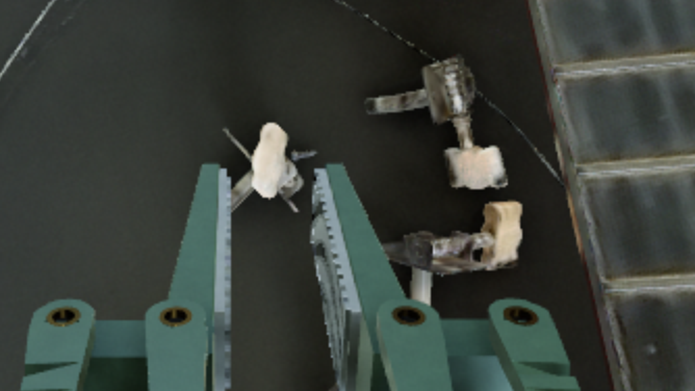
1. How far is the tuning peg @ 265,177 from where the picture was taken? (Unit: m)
About 0.245 m.
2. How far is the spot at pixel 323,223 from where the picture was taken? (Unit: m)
About 0.194 m.
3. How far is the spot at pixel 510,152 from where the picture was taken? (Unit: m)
About 0.291 m.
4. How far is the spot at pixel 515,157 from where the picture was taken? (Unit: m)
About 0.291 m.
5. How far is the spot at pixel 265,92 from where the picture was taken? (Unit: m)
About 0.298 m.
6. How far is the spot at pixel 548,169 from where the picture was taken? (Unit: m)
About 0.290 m.
